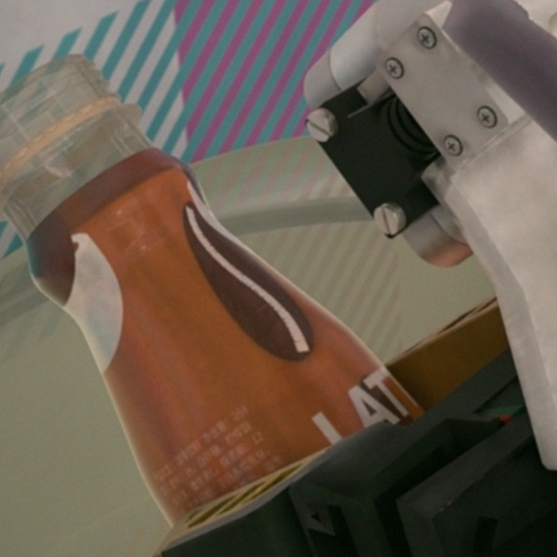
The distance between the lens and the brown plastic bottle at 141,298 is 13.8 inches.
The distance between the lens and point 436,6 is 9.5 inches.
The distance between the lens and point 432,469 is 11.1 inches.
The range from the camera to point 127,78 is 18.5 inches.
Point 541,480 appears at a camera distance of 10.7 inches.
Point 237,361 sits 13.5 inches from the camera.
Point 485,493 has a depth from the camera of 10.5 inches.
A straight line from the brown plastic bottle at 141,298 to point 432,469 would be 3.6 inches long.
